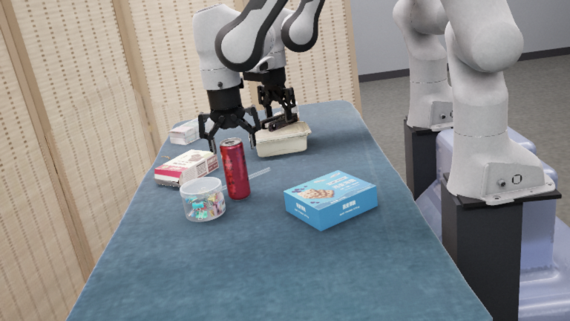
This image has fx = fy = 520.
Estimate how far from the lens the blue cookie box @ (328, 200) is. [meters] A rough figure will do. I'd say 1.1 metres.
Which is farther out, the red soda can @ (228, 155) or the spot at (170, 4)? The spot at (170, 4) is deeper.
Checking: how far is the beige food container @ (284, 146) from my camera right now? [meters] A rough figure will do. Roughly 1.5 metres.
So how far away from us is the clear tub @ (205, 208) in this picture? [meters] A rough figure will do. Estimated at 1.2 metres.
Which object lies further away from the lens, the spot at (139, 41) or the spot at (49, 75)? Looks like the spot at (139, 41).
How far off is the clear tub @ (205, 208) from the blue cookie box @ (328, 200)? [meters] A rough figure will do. Close to 0.3 metres.
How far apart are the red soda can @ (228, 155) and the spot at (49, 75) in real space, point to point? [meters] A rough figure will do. approx 0.9 metres
